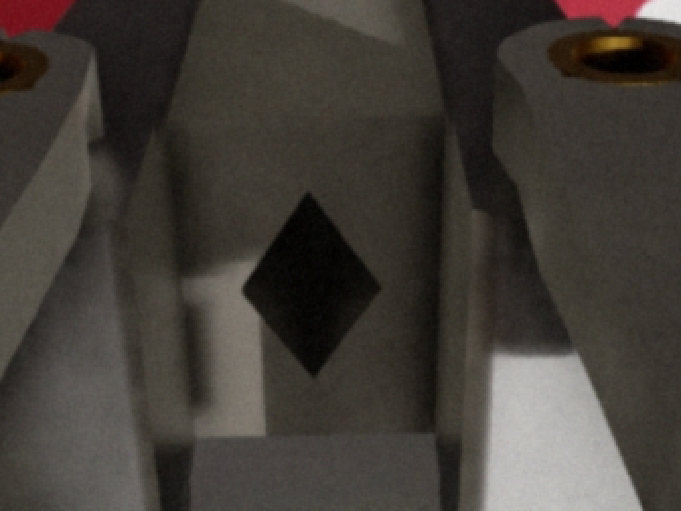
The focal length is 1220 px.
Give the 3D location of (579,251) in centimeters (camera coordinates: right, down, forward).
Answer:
(0.7, 0.0, 3.7)

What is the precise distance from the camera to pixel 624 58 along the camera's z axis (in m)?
0.05

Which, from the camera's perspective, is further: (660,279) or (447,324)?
(447,324)

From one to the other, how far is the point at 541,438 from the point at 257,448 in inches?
3.47

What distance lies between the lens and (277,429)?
0.223 feet

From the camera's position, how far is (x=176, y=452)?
0.06 metres

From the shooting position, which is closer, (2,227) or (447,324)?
(2,227)

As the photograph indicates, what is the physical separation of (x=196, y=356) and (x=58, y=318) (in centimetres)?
1.8

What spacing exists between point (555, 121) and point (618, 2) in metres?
0.10

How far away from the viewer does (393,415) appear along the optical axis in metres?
0.07

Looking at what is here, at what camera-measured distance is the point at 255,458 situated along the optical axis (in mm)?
137

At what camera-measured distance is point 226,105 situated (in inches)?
2.38

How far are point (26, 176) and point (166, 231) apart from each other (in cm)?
1.9

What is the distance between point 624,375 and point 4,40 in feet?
0.10

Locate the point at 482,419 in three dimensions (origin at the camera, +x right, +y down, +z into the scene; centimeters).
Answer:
(0.6, 0.7, 5.2)

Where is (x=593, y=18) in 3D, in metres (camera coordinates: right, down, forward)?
(0.011, -0.010, 0.053)

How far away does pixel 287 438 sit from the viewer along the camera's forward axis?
0.14 meters

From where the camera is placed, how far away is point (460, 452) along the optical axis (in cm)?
5.4

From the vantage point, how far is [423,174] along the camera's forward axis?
60 mm

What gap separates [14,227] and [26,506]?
0.02 m
